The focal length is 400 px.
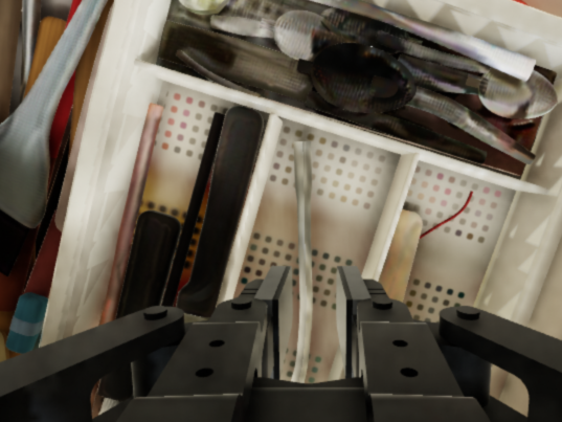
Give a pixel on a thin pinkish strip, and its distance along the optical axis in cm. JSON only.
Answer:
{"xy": [131, 216], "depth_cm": 20.1}

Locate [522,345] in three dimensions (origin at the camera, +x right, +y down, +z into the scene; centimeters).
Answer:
(4.5, 2.5, 7.1)

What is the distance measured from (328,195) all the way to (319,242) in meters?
0.024

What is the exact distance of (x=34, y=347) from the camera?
0.690 feet

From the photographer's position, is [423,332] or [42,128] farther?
[42,128]

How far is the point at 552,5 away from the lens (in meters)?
0.187

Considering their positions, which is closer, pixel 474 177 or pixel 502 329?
pixel 502 329

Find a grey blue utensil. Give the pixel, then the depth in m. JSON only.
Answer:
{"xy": [17, 200], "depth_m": 0.198}

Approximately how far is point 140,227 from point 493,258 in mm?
175

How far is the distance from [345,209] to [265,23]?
0.302 ft

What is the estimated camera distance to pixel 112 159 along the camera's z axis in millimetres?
176

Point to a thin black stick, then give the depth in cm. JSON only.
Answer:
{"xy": [195, 195], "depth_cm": 19.7}

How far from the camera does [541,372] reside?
6.4cm

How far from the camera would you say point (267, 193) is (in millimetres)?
200

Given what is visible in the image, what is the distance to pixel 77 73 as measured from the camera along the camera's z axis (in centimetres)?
19.4

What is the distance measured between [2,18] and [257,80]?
126 mm

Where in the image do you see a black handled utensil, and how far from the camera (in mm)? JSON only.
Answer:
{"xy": [151, 279], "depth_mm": 203}

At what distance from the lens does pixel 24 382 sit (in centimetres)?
6.6

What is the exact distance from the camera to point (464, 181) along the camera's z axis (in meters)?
0.190

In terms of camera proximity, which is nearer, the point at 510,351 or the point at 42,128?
the point at 510,351

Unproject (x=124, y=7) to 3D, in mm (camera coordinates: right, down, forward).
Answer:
(-58, -76, 158)
